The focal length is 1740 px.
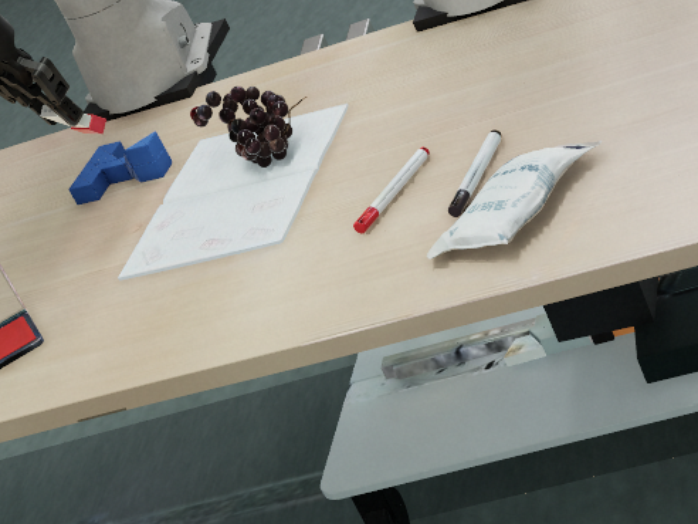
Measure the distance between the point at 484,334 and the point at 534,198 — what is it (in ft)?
2.989

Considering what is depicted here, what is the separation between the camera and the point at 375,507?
2.486 meters

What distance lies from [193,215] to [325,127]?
194 millimetres

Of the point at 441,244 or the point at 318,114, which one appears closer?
the point at 441,244

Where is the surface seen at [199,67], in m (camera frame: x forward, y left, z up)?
(2.365, 0.203, 0.264)

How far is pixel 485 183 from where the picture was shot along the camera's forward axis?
1.748 m

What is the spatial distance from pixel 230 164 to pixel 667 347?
0.661m

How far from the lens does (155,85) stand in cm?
234.4

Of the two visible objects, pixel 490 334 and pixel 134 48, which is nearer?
pixel 134 48

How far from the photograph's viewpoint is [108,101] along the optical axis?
2.365m

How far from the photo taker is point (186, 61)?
2387mm

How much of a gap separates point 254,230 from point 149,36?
0.513 meters

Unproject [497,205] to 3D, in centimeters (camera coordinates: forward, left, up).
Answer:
(169.0, -14.5, 5.5)

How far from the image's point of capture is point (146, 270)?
1.950 metres

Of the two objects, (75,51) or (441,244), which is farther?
(75,51)

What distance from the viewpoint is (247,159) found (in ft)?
6.662

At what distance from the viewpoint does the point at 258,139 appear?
6.703ft
